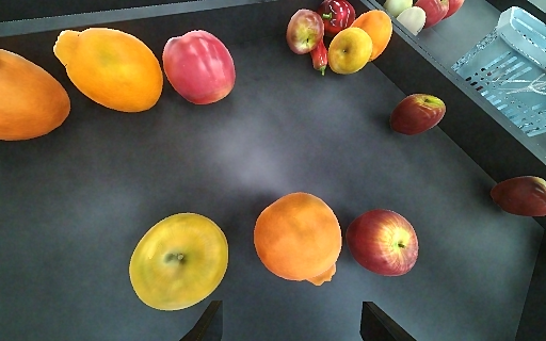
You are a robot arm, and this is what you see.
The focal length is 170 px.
3D distance between pixel [324, 87] and pixel [161, 109]: 32.4 centimeters.
closer: pixel [161, 109] or the yellow apple at [173, 263]: The yellow apple at [173, 263].
true distance the yellow apple at [173, 263] to the orange tangelo at [294, 227]: 11.0 centimeters.
distance the yellow round fruit at [350, 42] to pixel [195, 93]: 31.3 centimeters.
pixel [426, 199] distance from pixel [299, 223]: 30.9 centimeters.
